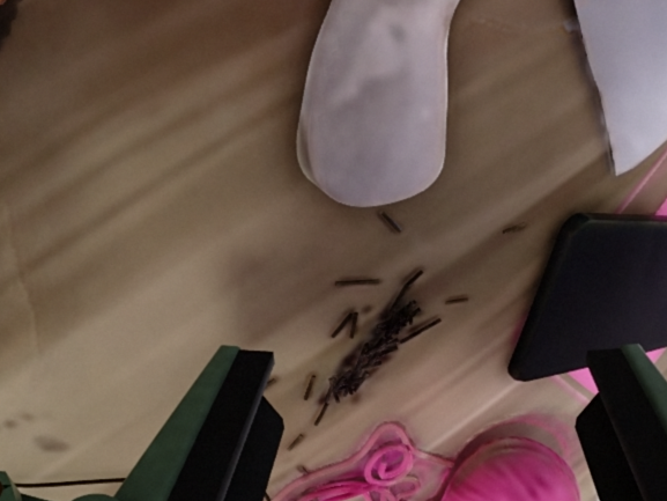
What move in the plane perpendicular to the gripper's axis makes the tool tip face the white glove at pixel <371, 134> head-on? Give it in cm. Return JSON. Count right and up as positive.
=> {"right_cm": -1.4, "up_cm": 4.8}
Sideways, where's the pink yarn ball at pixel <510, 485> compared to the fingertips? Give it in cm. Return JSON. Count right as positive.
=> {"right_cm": 3.6}
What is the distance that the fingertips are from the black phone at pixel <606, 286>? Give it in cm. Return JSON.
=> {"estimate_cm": 14.7}
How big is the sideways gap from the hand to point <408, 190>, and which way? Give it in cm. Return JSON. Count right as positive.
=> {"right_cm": -0.5}
